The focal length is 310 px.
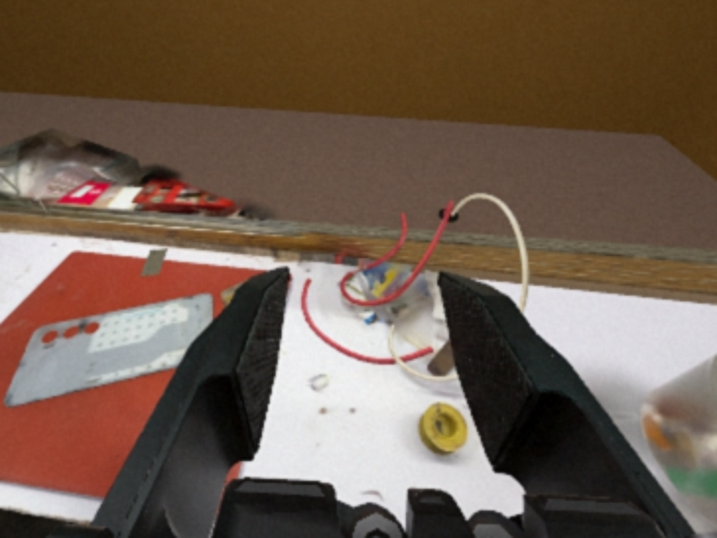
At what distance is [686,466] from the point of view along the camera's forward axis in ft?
0.755

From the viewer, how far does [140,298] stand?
292mm

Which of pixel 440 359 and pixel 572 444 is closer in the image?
pixel 572 444

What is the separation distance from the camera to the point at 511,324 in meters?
0.069

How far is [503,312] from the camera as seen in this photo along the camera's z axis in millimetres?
72

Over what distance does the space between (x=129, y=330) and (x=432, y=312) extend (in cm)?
28.7

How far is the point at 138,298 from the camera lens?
29.2 centimetres

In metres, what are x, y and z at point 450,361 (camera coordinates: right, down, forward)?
(0.075, 0.079, 0.279)

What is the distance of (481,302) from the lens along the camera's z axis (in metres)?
0.076

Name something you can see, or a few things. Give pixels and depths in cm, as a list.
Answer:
- red mat (85, 430): 21.9 cm
- yellow spool (446, 424): 25.0 cm
- translucent plastic tub (696, 440): 22.2 cm
- grey phone back cover (77, 363): 24.6 cm

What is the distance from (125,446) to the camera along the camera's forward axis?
216 mm

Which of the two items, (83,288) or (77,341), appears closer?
(77,341)

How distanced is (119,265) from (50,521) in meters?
0.278

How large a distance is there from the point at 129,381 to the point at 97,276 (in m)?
0.138

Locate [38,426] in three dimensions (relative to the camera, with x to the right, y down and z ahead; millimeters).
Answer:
(-245, 120, 217)

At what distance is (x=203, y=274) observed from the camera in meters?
0.318

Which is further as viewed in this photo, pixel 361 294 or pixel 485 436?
pixel 361 294

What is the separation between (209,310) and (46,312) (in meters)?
0.160
